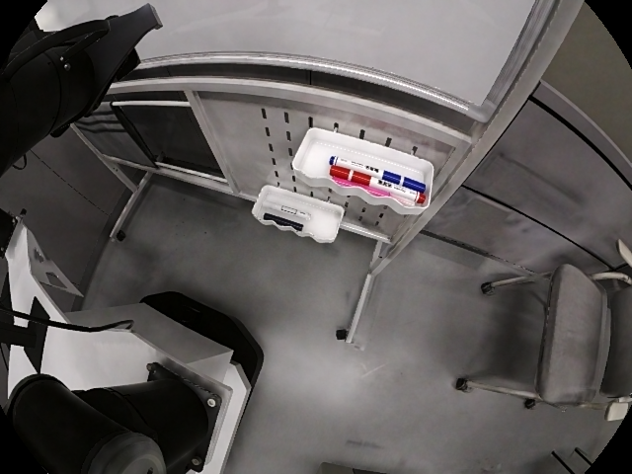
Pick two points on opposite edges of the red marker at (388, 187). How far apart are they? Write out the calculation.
Actual size ≈ 14.3 cm
Edges: (329, 168), (425, 199)
Size in pixels = √((425 - 329)² + (199 - 168)²) = 101 px
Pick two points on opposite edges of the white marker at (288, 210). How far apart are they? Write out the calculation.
Actual size ≈ 11.7 cm
Edges: (262, 203), (310, 217)
Size in pixels = √((310 - 262)² + (217 - 203)²) = 50 px
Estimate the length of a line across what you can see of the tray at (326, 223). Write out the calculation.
Actual size ≈ 20.0 cm
Edges: (257, 198), (339, 225)
Size in pixels = √((339 - 257)² + (225 - 198)²) = 86 px
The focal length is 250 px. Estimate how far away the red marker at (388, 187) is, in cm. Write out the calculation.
Depth = focal length · actual size / size in pixels = 250 · 14.3 / 101 = 35.4 cm
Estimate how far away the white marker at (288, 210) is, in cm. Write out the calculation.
Depth = focal length · actual size / size in pixels = 250 · 11.7 / 50 = 58.5 cm
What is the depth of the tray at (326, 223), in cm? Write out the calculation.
Depth = focal length · actual size / size in pixels = 250 · 20.0 / 86 = 58.1 cm
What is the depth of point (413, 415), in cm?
73.9
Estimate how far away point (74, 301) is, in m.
0.792
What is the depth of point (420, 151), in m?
0.323
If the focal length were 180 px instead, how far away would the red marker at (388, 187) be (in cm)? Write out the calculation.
Depth = focal length · actual size / size in pixels = 180 · 14.3 / 101 = 25.5 cm
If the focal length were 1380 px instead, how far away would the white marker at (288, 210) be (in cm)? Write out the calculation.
Depth = focal length · actual size / size in pixels = 1380 · 11.7 / 50 = 322.9 cm
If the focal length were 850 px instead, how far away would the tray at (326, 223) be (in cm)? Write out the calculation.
Depth = focal length · actual size / size in pixels = 850 · 20.0 / 86 = 197.7 cm
